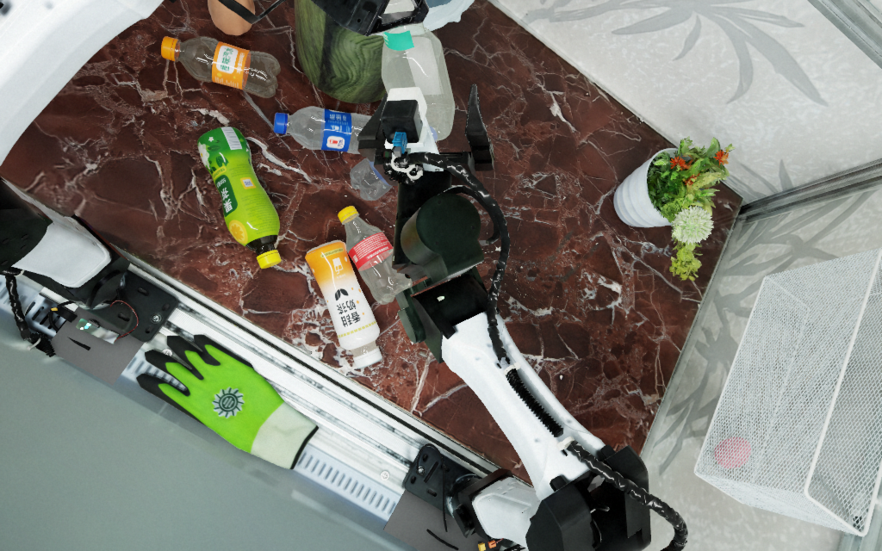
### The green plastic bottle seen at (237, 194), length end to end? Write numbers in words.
One hundred eighty millimetres

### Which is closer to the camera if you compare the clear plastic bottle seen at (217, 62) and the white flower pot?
The clear plastic bottle

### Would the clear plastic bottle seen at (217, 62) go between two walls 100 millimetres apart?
Yep

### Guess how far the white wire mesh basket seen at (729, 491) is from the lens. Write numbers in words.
Seven hundred forty-four millimetres

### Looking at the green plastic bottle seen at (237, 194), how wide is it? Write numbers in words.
Fifty-five millimetres

